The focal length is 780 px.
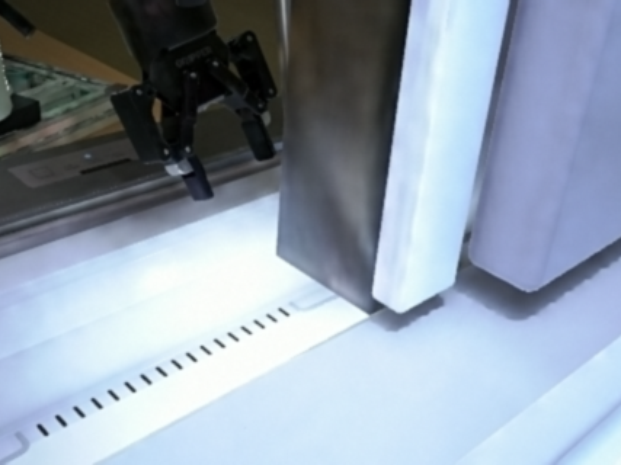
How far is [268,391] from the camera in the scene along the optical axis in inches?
16.14

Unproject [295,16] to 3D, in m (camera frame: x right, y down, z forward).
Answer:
(-0.009, -0.132, 0.480)

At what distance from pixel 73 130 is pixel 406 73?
748 mm

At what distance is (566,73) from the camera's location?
0.402m

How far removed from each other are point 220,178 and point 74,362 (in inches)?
8.63

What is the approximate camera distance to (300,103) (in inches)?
19.73

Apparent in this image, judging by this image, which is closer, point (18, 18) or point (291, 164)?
point (291, 164)

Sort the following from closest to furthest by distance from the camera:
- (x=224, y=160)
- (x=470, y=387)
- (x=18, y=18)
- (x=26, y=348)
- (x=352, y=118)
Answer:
1. (x=470, y=387)
2. (x=352, y=118)
3. (x=26, y=348)
4. (x=224, y=160)
5. (x=18, y=18)

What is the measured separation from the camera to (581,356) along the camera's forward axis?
45.5cm

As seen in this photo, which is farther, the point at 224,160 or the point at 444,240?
the point at 224,160

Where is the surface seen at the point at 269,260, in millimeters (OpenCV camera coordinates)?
(-40, 28, 775)

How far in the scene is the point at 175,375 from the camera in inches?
27.83

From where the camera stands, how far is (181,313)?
71.7 centimetres

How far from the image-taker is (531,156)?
432mm

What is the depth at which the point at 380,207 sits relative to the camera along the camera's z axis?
1.562ft

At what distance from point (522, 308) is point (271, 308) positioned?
1.166 ft

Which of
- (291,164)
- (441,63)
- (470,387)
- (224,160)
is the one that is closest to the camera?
(441,63)

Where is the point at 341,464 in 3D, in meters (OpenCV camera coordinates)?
(0.014, 0.110, 0.370)

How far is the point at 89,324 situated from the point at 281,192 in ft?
0.721

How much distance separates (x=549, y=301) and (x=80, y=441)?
38.3 cm

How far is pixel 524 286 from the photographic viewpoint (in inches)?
18.29

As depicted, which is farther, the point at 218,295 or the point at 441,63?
the point at 218,295

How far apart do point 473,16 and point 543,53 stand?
52 millimetres
